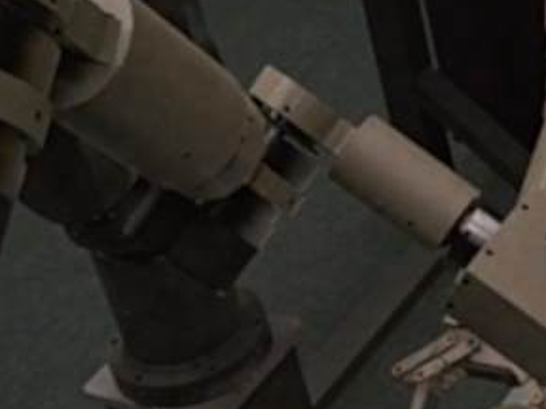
[request] Check which of the point at (328,392) and the point at (402,373) is farther from the camera.
[reply] the point at (328,392)
[request] Roughly how far is the point at (190,313) from the point at (103,245) in the actual scene? Use centimetres.
[reply] approx. 9 centimeters
[request] Where along the depth axis is the point at (416,292), counting from the camera? Use centimetres.
[reply] approx. 251 centimeters
[request] For this image, is the point at (253,351) less than 300 centimeters away from the camera?
[reply] yes
[request] Report the depth value at the point at (103,245). Use centimetres.
[reply] approx. 121 centimeters
[request] Estimate the distance from the camera to the point at (190,313). Use centimetres.
[reply] approx. 126 centimeters
[request] How distant is the point at (402,373) from the point at (226,211)? Use centimetres.
[reply] approx. 33 centimeters
